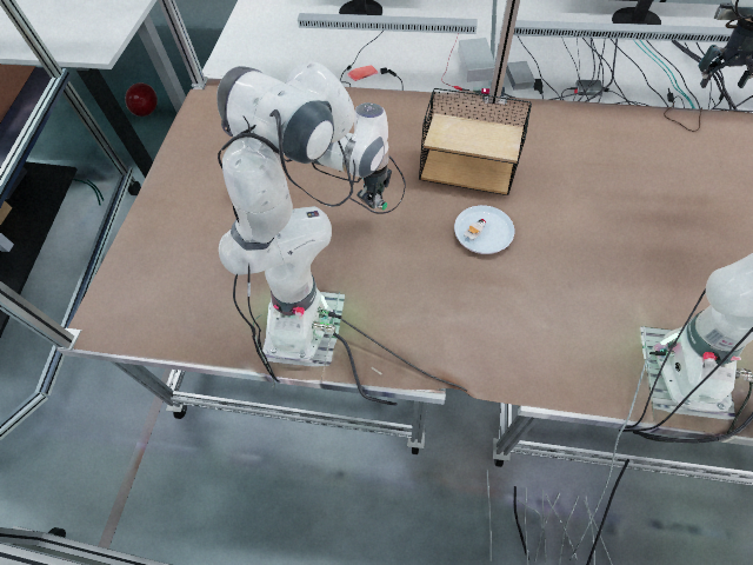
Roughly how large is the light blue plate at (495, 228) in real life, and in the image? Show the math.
Physical size ≈ 18.6 cm
Edges: (454, 230), (514, 230)
Size in the image = 514 - 454 = 60 px
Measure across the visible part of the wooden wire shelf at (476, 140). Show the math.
Physical size ≈ 31.4 cm
Edges: (422, 131), (522, 149)
Size in the image = sqrt((522 - 422)^2 + (149 - 131)^2) = 102 px
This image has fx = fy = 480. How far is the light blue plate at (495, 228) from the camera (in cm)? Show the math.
Distance from the camera = focal length * physical size / size in the image = 480 * 18.6 / 60 = 148.8 cm
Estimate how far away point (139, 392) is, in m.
2.08
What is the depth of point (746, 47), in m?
1.12
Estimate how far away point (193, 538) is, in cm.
178.5
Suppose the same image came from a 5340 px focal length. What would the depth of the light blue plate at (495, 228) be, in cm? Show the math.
Distance from the camera = focal length * physical size / size in the image = 5340 * 18.6 / 60 = 1655.4 cm
